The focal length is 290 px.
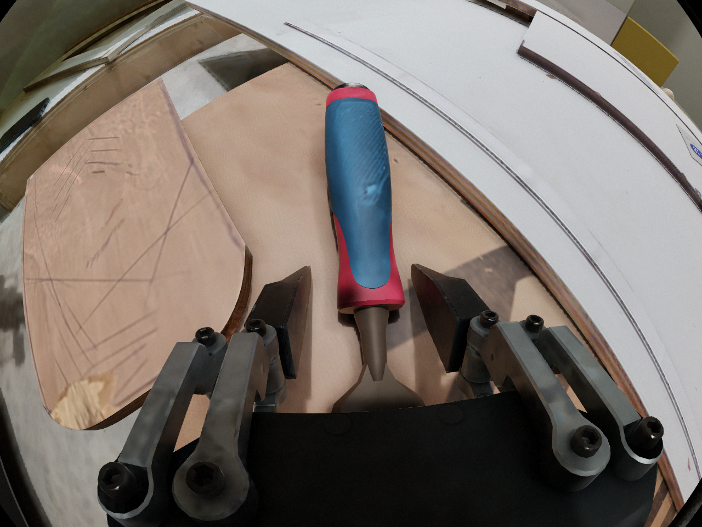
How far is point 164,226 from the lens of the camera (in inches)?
5.29

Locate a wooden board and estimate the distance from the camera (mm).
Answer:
(132, 250), 128 mm

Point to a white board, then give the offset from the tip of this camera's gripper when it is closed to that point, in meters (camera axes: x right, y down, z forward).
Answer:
[604, 74], offset (0.342, -0.262, 0.097)

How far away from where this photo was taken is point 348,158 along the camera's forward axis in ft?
0.445

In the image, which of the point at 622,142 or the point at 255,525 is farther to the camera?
the point at 622,142

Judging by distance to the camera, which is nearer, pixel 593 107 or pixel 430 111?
pixel 430 111

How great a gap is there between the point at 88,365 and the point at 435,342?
0.547ft

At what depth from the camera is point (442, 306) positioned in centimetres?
9.1

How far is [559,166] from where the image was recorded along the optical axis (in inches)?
6.70

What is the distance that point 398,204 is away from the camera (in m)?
0.163

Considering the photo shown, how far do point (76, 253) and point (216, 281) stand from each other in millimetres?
109

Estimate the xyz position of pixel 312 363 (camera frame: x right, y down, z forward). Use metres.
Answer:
(-0.017, 0.045, 0.127)

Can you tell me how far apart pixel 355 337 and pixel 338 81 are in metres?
0.182

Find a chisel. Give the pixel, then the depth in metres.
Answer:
[352,140], 0.139 metres

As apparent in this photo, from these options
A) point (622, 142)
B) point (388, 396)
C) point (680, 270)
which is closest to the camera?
point (388, 396)

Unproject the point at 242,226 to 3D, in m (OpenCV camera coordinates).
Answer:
(-0.060, -0.020, 0.153)

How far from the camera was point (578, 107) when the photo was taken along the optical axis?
0.708 feet

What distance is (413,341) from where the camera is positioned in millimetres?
133

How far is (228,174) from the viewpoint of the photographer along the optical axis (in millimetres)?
167

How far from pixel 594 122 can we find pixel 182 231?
37.7 centimetres
